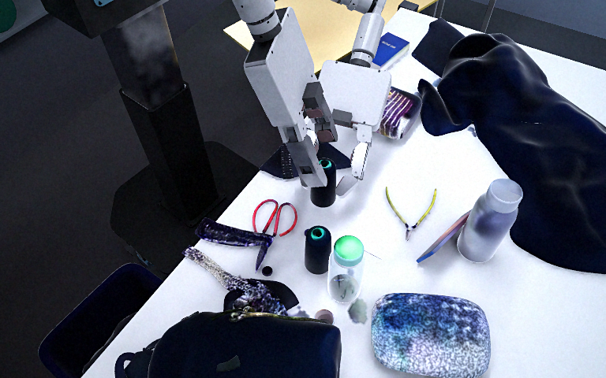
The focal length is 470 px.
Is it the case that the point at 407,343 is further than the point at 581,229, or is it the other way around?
the point at 581,229

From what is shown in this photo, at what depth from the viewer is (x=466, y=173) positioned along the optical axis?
110.8 cm

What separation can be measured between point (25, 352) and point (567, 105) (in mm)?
1864

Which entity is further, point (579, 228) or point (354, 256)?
point (579, 228)

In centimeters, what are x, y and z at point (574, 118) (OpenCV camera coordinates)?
(67.0, -17.4, 115.8)

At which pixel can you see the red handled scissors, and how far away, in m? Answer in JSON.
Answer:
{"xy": [278, 211], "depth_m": 1.042}

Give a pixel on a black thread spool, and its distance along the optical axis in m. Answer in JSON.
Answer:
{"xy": [317, 264], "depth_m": 0.916}

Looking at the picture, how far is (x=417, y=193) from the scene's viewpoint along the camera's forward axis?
1076 millimetres

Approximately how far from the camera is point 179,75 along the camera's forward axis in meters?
1.234

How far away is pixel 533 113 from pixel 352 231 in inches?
22.66

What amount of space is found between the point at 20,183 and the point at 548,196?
2082mm

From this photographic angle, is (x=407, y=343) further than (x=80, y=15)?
No

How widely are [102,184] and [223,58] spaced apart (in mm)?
987

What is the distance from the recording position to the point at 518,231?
38.83 inches

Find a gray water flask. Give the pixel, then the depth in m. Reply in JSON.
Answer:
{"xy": [472, 243], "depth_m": 0.923}

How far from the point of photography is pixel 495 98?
120.0 centimetres

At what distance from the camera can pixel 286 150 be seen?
3.762 ft

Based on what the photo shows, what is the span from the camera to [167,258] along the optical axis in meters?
1.544

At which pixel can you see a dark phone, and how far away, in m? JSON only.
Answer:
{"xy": [435, 246], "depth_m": 0.911}

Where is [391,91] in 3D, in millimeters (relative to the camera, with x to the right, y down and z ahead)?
(224, -246, 1185)

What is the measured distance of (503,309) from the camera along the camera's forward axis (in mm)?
904

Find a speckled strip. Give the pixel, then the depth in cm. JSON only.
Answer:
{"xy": [263, 297], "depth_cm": 91.5}
